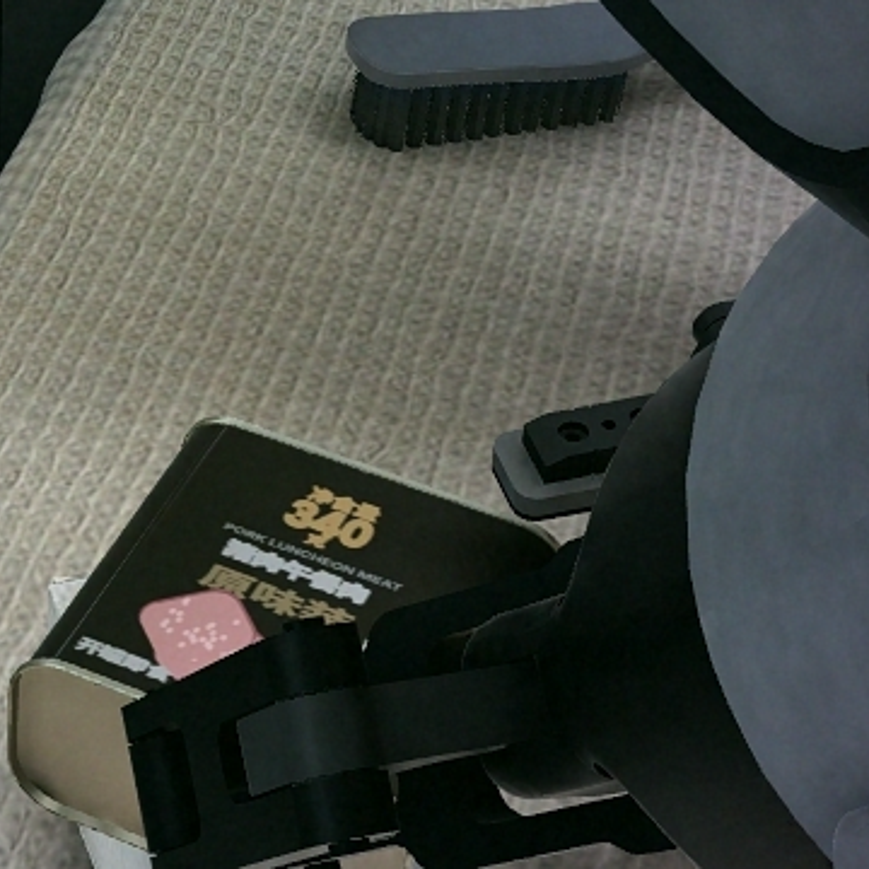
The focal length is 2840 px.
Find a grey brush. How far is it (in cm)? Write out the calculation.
Pixel: (592, 49)
Opposite edges: (354, 85), (639, 65)
Apparent size = sqrt((639 - 354)^2 + (85 - 65)^2) = 286 px
Physical size: about 9.5 cm
Distance = focal length * physical size / apparent size = 2840 * 9.5 / 286 = 94.3 cm
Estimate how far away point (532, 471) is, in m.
0.60
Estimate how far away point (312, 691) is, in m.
0.32
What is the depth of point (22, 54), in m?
1.06
